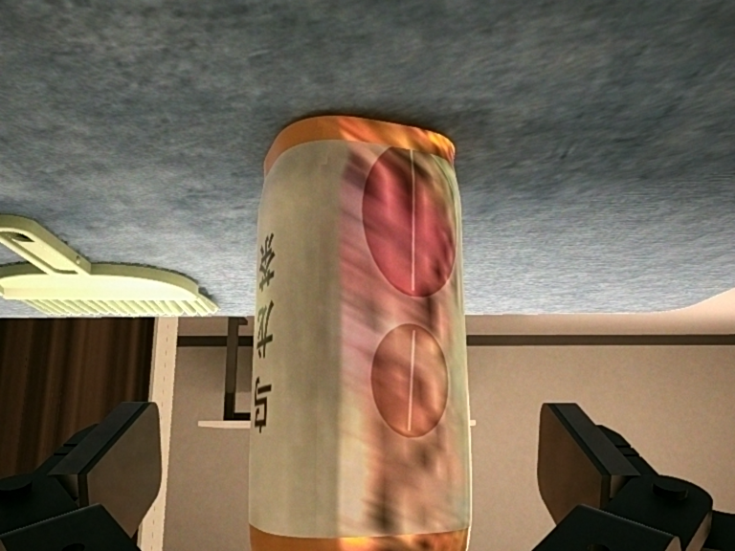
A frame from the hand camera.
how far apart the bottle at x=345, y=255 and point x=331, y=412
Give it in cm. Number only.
4.4
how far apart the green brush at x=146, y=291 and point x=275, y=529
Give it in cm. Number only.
26.2
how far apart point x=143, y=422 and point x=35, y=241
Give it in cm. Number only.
20.7
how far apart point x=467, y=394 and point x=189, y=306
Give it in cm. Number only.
29.9
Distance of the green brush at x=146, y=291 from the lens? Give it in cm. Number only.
40.2
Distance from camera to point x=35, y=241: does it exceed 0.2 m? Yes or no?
Yes.
